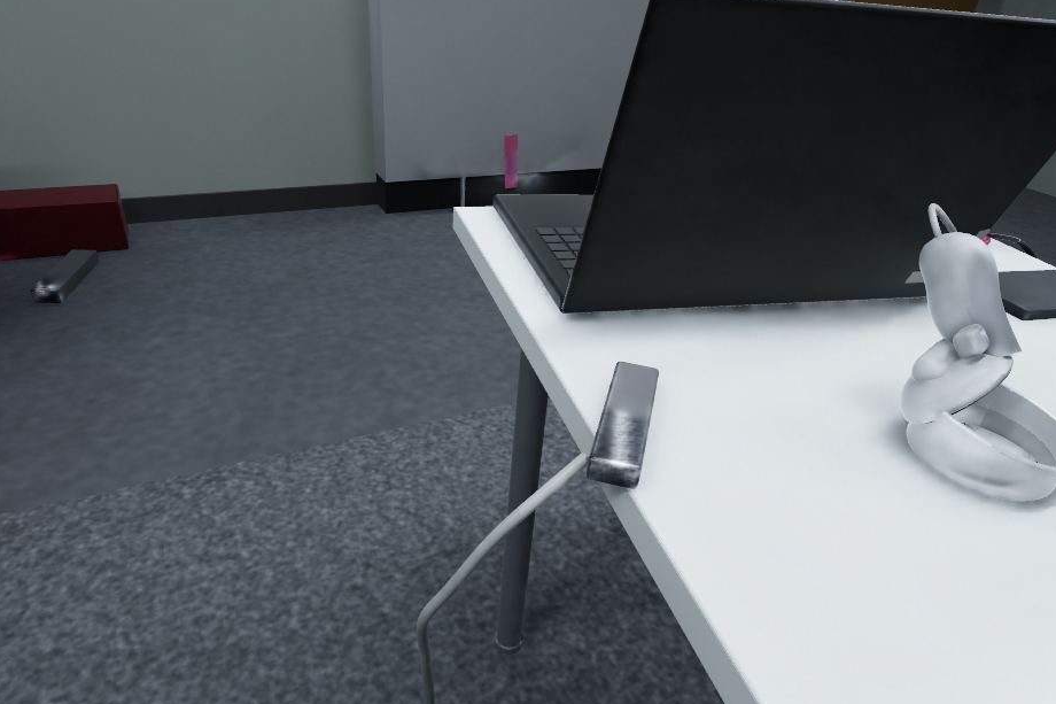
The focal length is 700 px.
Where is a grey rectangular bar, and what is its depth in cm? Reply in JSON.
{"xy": [621, 418], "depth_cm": 40.5}
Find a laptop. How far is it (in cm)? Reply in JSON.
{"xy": [824, 204], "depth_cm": 51.0}
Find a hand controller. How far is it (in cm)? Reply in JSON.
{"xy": [934, 409], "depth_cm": 39.9}
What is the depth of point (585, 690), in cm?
107.8
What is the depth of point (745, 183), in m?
0.476
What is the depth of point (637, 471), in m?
0.368
